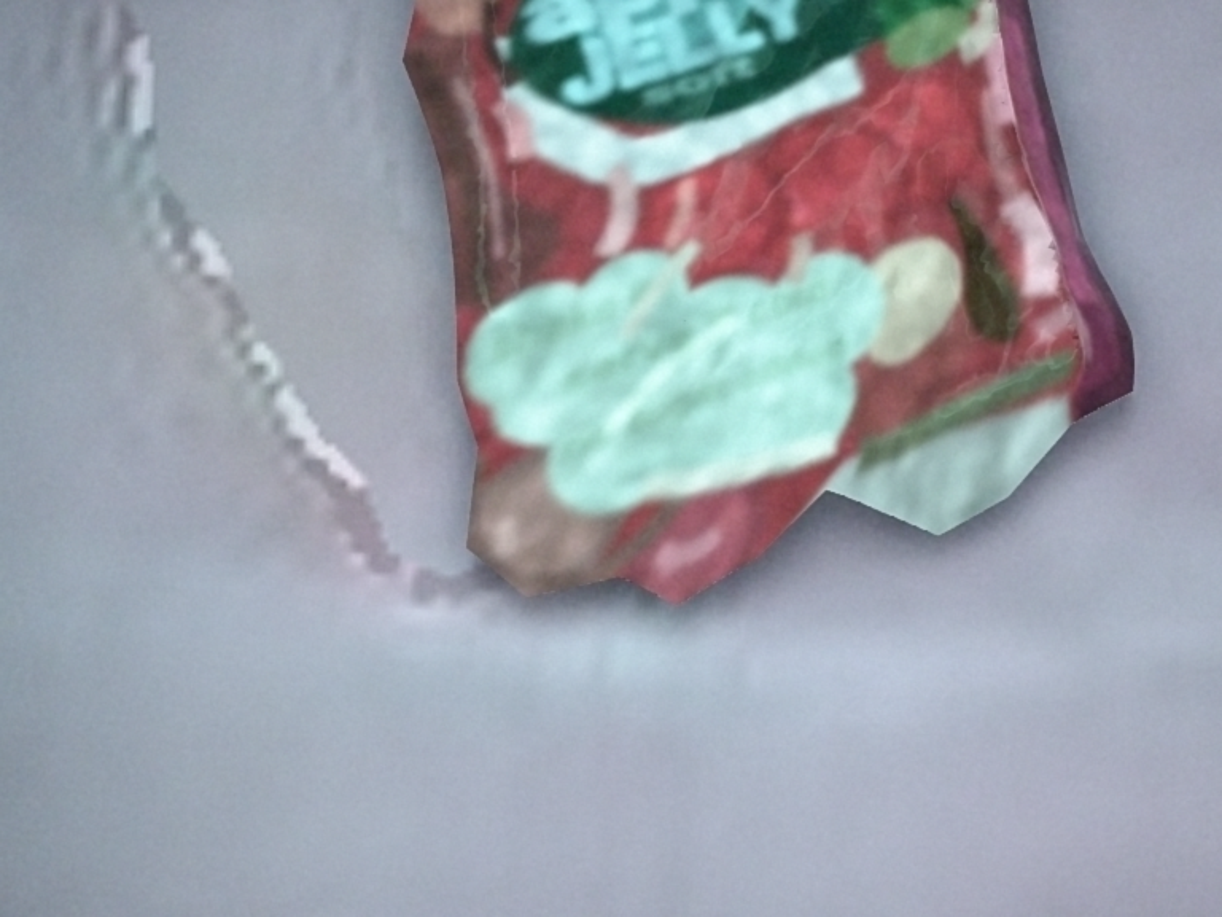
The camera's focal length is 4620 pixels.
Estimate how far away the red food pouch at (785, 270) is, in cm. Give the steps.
Actual size ≈ 9.2 cm
Endpoints: (456, 314), (1081, 232)
Size in the image = √((1081 − 456)² + (314 − 232)²) = 630 px
Depth = focal length × actual size / size in the image = 4620 × 9.2 / 630 = 67.5 cm
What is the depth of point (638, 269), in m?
0.666
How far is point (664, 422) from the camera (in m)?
0.668
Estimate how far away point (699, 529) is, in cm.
67.1
